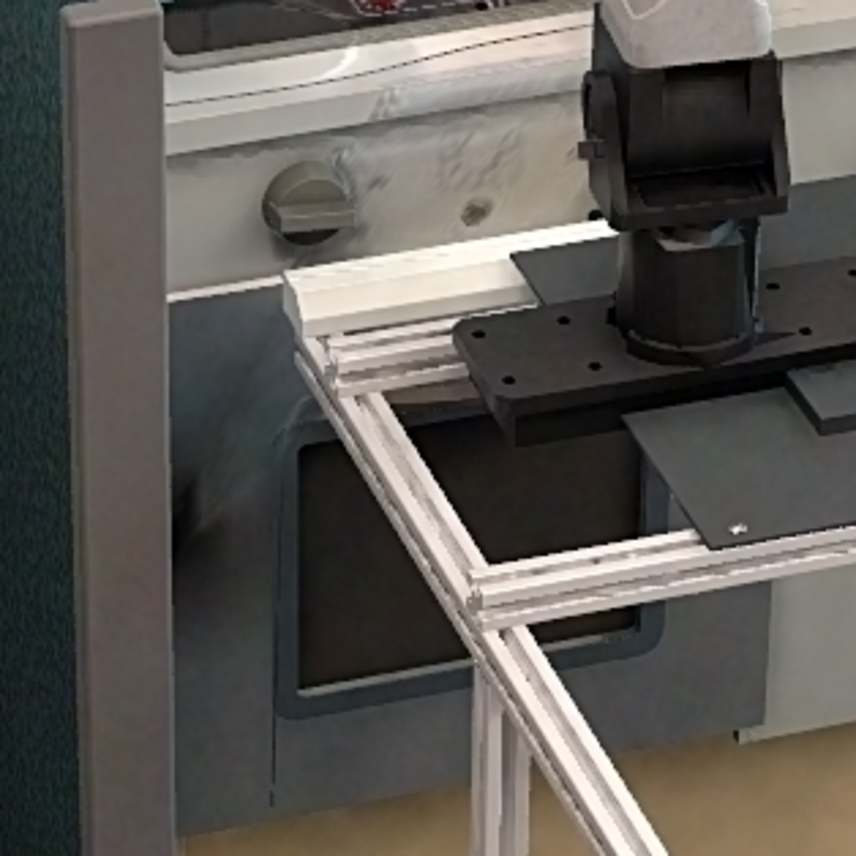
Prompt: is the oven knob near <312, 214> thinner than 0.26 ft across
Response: yes

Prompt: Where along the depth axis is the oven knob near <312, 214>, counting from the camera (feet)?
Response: 9.1 ft

